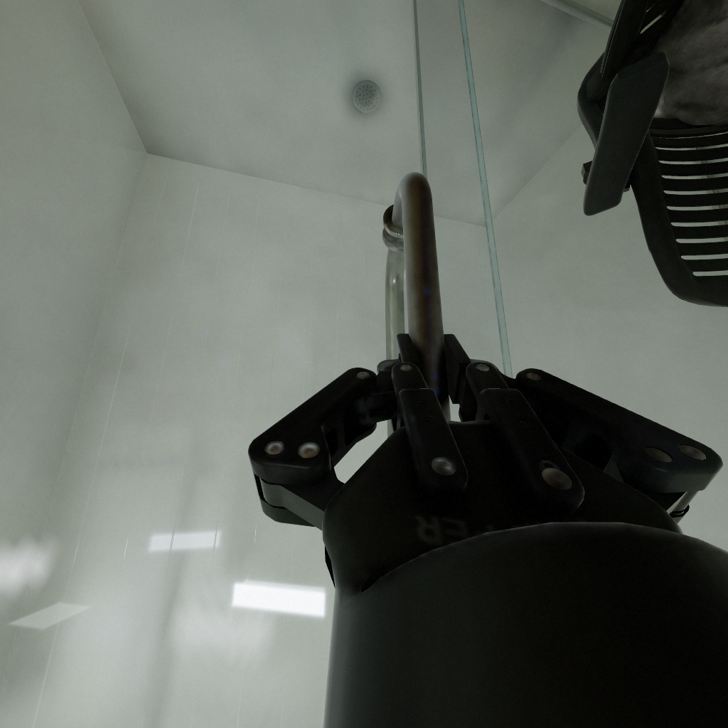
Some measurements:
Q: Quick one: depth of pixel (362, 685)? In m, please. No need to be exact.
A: Approx. 0.04 m.
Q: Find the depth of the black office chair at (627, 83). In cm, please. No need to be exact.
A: Approx. 34 cm.
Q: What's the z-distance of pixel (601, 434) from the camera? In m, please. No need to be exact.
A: Approx. 0.10 m.
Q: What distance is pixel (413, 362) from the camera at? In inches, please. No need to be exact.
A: Approx. 5 in.
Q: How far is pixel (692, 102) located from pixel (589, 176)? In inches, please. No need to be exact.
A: Approx. 9 in.
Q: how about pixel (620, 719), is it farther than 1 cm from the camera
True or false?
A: True.
